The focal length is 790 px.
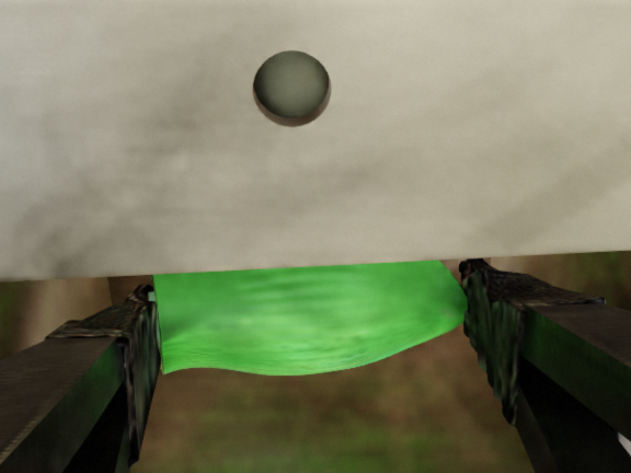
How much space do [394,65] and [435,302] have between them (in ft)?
0.221

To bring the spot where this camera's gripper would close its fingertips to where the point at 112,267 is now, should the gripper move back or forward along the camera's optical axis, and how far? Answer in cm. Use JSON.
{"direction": "back", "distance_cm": 5.4}

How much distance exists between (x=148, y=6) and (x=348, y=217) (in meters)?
0.033

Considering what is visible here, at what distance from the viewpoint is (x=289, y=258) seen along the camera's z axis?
0.098 metres

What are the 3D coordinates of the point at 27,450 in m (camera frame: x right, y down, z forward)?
(-0.031, 0.023, 0.084)

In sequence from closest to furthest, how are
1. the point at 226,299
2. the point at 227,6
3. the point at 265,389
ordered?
the point at 227,6 → the point at 226,299 → the point at 265,389

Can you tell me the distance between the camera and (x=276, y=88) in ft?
0.299

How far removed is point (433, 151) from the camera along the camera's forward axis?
0.305 feet

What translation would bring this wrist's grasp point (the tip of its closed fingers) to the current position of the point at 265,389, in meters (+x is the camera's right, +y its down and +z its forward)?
(-0.011, 0.025, 0.034)

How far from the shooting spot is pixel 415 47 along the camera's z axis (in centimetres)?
8.7

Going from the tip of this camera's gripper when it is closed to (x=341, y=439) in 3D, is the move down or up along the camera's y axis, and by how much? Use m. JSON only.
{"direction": "down", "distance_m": 0.033}

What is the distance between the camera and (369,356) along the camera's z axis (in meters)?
0.150

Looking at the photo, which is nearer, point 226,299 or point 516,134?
point 516,134

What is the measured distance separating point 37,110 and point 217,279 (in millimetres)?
59

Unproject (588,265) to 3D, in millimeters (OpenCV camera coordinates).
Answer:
(49, 5, 144)

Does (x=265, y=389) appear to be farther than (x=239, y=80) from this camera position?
Yes

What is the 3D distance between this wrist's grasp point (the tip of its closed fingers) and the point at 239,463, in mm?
41

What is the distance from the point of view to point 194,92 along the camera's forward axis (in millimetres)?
88

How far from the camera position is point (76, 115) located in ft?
0.290

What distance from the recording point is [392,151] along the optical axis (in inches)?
3.65

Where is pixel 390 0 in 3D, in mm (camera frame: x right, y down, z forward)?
(8, -25, 85)

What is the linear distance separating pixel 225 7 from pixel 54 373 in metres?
0.053

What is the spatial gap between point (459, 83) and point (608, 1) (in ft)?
0.058

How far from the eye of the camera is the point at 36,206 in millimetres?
93

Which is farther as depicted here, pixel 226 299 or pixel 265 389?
pixel 265 389

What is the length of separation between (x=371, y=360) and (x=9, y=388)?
0.075m

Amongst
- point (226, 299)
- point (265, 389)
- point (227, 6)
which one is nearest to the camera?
point (227, 6)
